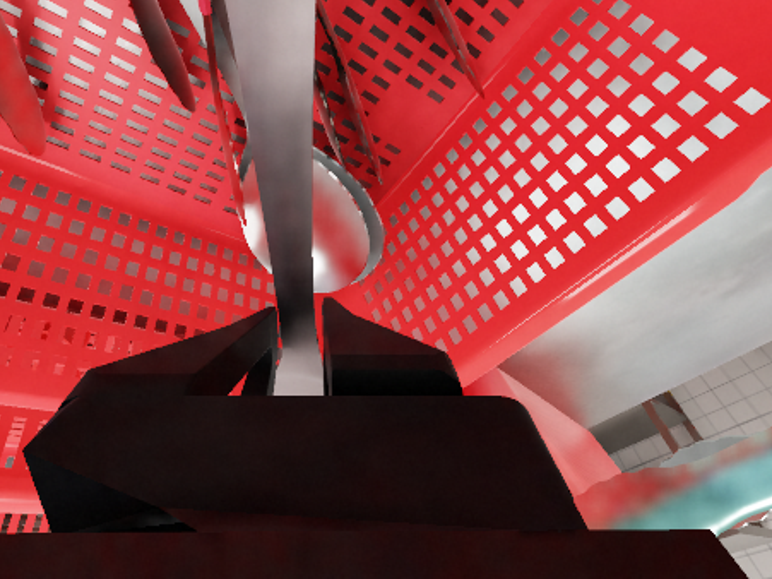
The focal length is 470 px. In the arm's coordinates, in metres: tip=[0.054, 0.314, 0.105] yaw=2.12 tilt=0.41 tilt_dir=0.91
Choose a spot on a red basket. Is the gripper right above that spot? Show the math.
Red basket: pixel (769, 40)
Going straight down, the gripper lands at: (276, 114)
Offset right in the picture ≈ 0.182 m
Offset up in the picture ≈ 0.053 m
Picture right, in the arm's axes = (cos(yaw), sin(yaw)) = (cos(2.12), sin(2.12)) = (-0.522, 0.853)
Picture up, in the arm's axes = (-sin(yaw), cos(yaw)) = (-0.853, -0.522)
Move = offset right * picture right + offset up * picture up = 0.182 * (-0.522, 0.853) + 0.053 * (-0.853, -0.522) = (-0.140, 0.128) m
Target = tip + move = (0.054, 0.314) + (-0.140, 0.128) = (-0.086, 0.442) m
Length of the move = sqrt((-0.140)^2 + 0.128^2) = 0.190 m
Lined up (within 0.02 m)? 0.190 >= 0.02, so no
